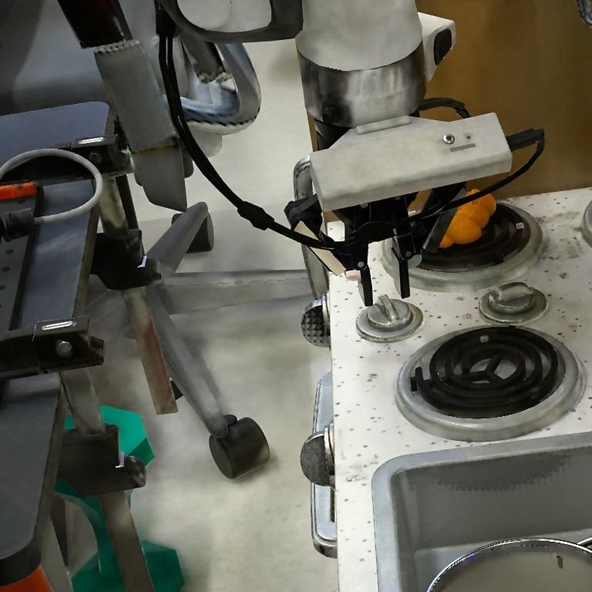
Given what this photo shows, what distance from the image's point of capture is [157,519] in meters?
2.092

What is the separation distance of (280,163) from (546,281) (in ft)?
5.163

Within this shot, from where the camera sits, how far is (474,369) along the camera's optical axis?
1.242m

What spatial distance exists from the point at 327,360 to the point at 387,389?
43.04 inches

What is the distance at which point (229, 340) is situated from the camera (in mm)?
2425

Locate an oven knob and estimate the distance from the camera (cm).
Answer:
(321, 471), 127.5 cm

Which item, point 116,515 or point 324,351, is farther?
point 324,351

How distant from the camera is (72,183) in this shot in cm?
130.4

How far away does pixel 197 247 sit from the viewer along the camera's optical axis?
2630 mm

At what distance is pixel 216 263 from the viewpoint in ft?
8.607

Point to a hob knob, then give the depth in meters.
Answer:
[380,311], 1.320 meters

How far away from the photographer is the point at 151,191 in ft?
6.329

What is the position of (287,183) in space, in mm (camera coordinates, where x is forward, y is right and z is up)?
(2820, -15, 187)

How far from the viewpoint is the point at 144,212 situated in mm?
2809

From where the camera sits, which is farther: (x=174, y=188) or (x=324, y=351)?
(x=324, y=351)

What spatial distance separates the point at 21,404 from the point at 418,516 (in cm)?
29.6

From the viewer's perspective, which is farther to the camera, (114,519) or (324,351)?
(324,351)

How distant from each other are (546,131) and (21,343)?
57.7 cm

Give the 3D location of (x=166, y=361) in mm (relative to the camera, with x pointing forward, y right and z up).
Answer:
(2210, -169, -85)
